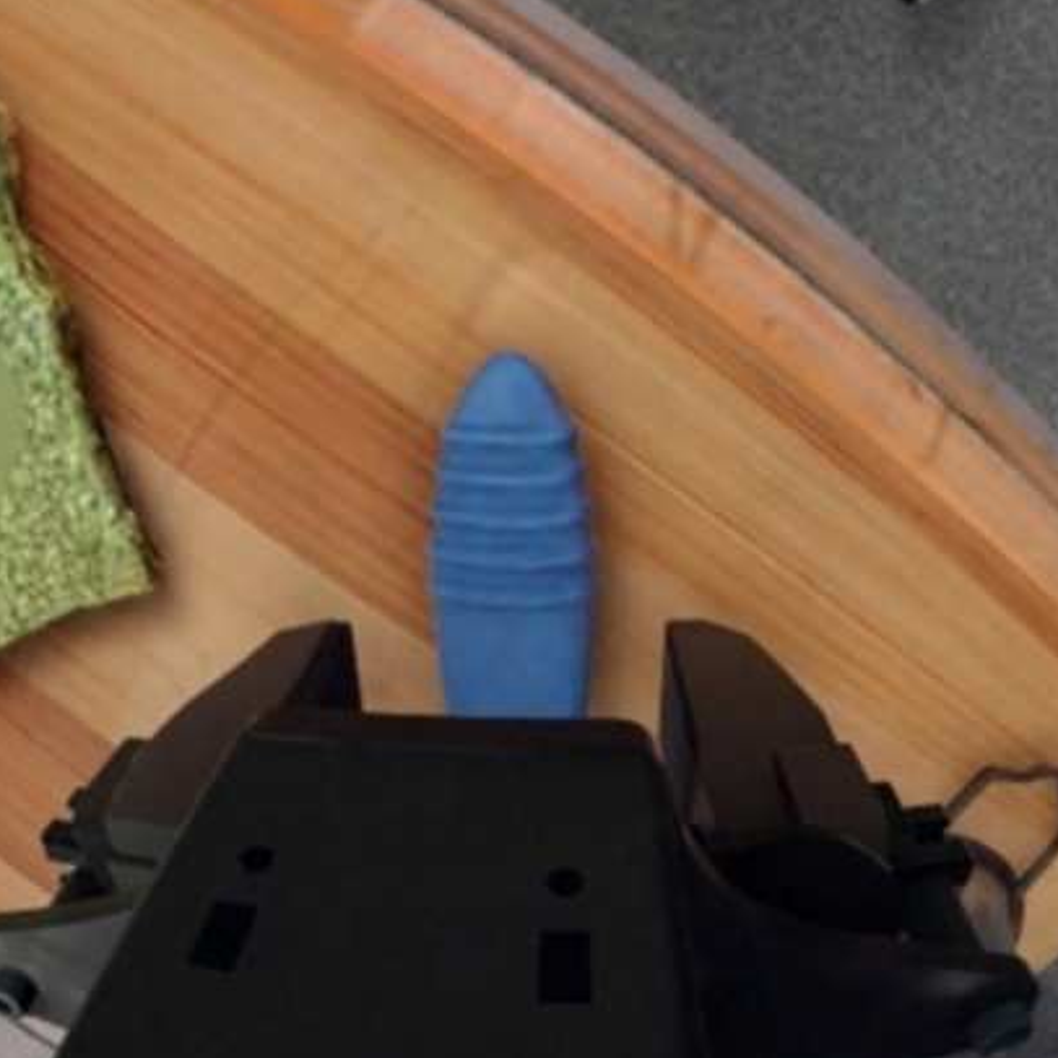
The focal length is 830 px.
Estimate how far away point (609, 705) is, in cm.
13.5
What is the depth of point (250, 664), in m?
0.099
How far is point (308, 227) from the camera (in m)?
0.112
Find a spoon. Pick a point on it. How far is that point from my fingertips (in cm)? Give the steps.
Where the fingertips would meet: pixel (515, 687), depth ≈ 12.0 cm
Spoon: pixel (539, 653), depth ≈ 11.3 cm
Forward = object depth − fingertip depth = 11.3 − 12.0 = -0.7 cm
Right of the fingertips ≈ 0.4 cm
Down from the fingertips ≈ -0.7 cm
Total distance = √(forward² + right² + down²) = √((-0.7)² + 0.4² + (-0.7)²) = 1.1 cm
